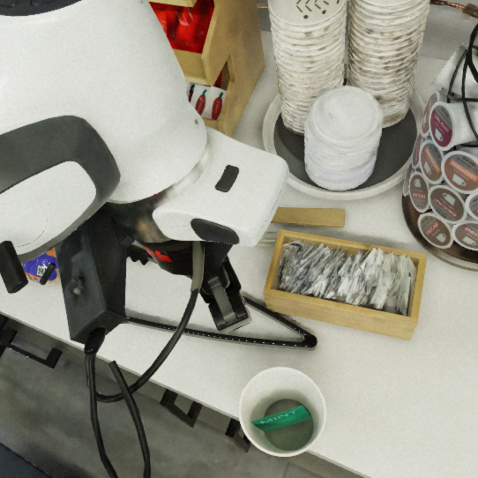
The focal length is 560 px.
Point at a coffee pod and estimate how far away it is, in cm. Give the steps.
Position in the image: (442, 115)
Edge pixels: (441, 101), (456, 144)
Size in the image = √((456 − 441)² + (144 − 101)²) = 46 px
True size ≈ 4.5 cm
Distance from the camera = focal length × true size / size in the image = 560 × 4.5 / 46 = 54.8 cm
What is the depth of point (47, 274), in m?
0.426
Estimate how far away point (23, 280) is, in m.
0.265
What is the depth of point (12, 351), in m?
1.754
